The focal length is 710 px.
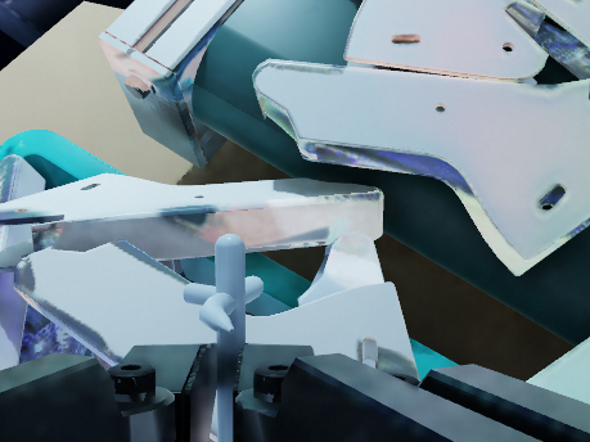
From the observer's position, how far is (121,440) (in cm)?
7.5

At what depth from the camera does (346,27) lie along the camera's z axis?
0.30 m

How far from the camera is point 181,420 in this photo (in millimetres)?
89

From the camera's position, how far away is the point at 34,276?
0.23 m

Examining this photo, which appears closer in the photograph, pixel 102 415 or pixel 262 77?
pixel 102 415

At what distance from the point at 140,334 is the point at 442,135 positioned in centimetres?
12.5

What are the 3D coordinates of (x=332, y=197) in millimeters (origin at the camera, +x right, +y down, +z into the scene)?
(14, -9, 273)

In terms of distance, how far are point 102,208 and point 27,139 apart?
0.09 m

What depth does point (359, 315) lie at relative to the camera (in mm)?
214

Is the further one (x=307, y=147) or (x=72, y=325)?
(x=307, y=147)

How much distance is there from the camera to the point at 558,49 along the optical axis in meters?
0.29

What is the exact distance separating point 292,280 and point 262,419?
0.21 meters

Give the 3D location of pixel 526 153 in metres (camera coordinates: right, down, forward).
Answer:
(0.080, -0.023, 0.249)

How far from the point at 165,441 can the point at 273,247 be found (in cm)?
19.2

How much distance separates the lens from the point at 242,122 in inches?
12.12

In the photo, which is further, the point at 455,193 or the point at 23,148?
the point at 23,148

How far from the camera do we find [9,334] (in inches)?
10.05

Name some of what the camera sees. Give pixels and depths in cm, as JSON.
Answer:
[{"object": "loose white bracket", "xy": [531, 168], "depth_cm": 24.7}]
